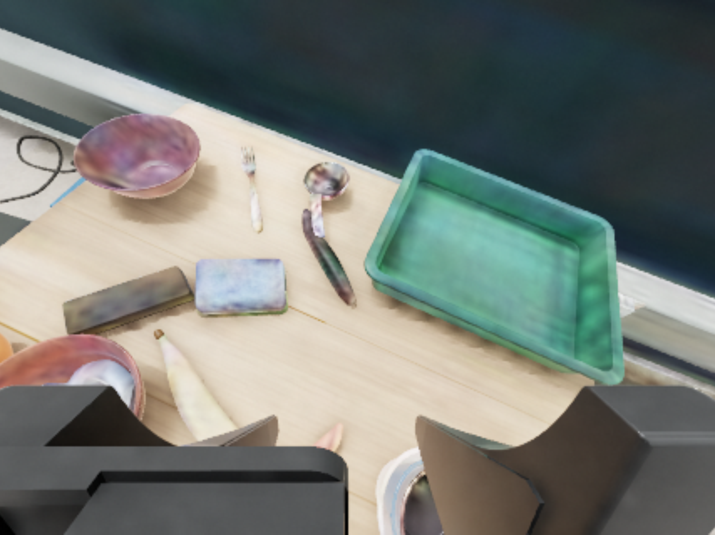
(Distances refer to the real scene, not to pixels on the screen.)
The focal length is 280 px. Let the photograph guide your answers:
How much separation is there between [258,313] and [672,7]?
62.5cm

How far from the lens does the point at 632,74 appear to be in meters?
0.408

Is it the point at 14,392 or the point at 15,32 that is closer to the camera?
the point at 14,392

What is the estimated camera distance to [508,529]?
0.069 m

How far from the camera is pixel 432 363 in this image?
38.0 centimetres

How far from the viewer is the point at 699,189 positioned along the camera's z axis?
0.501 m

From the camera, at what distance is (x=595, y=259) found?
0.467 meters

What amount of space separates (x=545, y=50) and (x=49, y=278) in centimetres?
74.2

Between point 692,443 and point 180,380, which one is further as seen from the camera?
point 180,380

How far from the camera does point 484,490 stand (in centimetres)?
8.0

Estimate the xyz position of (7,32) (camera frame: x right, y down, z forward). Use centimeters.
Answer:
(-90.2, -60.5, 68.6)

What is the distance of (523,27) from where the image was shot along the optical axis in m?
0.402

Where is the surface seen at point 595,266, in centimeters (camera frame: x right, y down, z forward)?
(37.3, -0.1, 46.0)

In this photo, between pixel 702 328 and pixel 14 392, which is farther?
pixel 702 328

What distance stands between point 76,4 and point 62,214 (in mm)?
550

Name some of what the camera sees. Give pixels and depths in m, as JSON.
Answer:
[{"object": "black eraser block", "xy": [106, 306], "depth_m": 0.318}, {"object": "blue grey sponge", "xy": [230, 276], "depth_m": 0.368}, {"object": "metal utensil", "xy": [255, 208], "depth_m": 0.440}, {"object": "purple bowl", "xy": [148, 171], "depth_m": 0.444}, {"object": "red brown bowl", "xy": [56, 360], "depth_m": 0.274}, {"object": "curved pale yellow rod", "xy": [186, 393], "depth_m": 0.292}]

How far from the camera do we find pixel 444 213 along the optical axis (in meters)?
0.508

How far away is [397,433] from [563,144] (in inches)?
21.46
